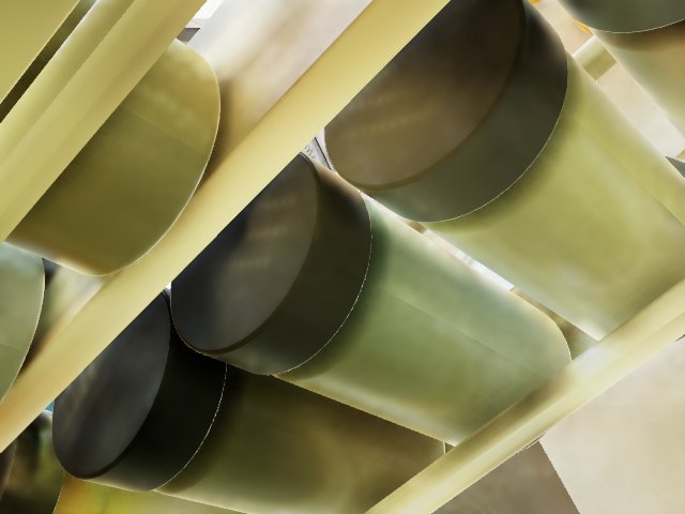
Using depth, how far is pixel [306, 9] from pixel [150, 225]? In cm, please. Round it.
=> about 5cm
Compute the norm of the vector from pixel [213, 152] to pixel [330, 15]. In cm, please. Round it.
=> about 3cm
Say how far pixel [375, 266] is from pixel [193, 134]. In cm, please. Round it.
=> about 6cm
the depth at pixel [150, 225]? In cm, please. Round it.
=> about 14cm
Determine whether pixel [213, 152] or pixel [270, 220] is closer to the camera.
=> pixel [213, 152]
Can you tell me which is farther away, pixel [306, 9] or pixel [375, 266]?
=> pixel [375, 266]
Range to pixel [330, 15]? In cm, please. Round it.
=> about 13cm
How far does the camera sit from pixel [193, 134]? In cm, please. Round it.
=> about 14cm
